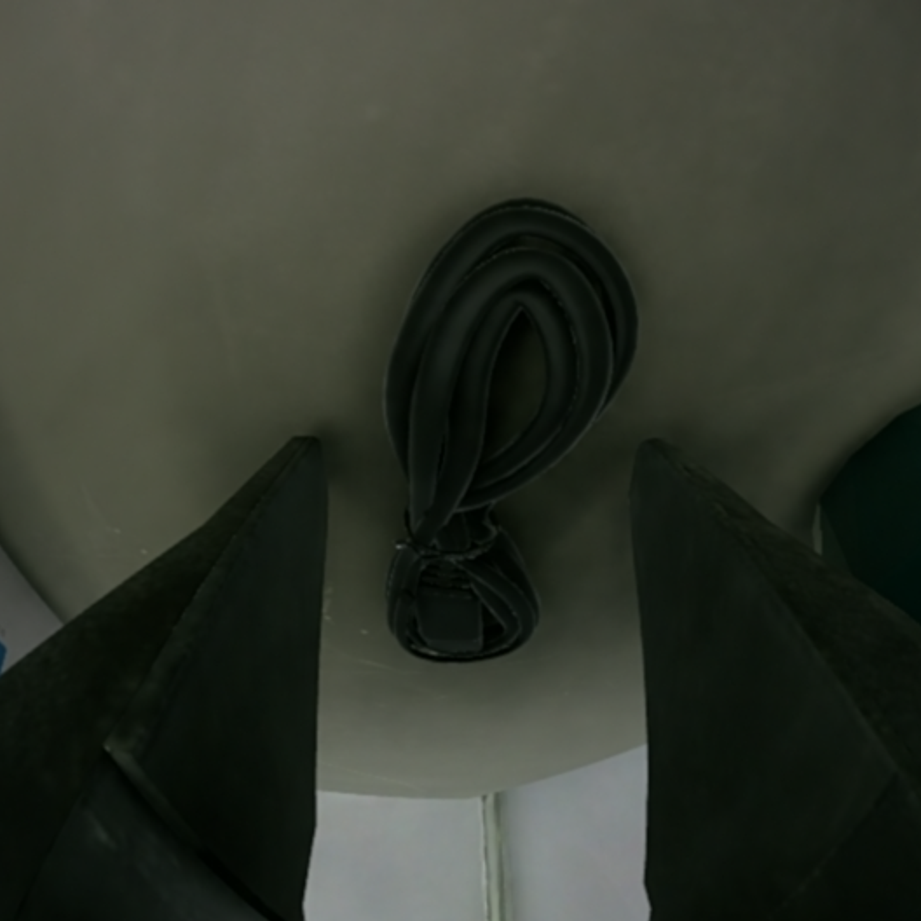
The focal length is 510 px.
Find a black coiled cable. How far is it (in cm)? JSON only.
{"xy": [424, 426], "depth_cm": 5.4}
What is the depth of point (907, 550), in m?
0.06
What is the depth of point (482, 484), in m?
0.07
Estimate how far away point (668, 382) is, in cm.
7.4
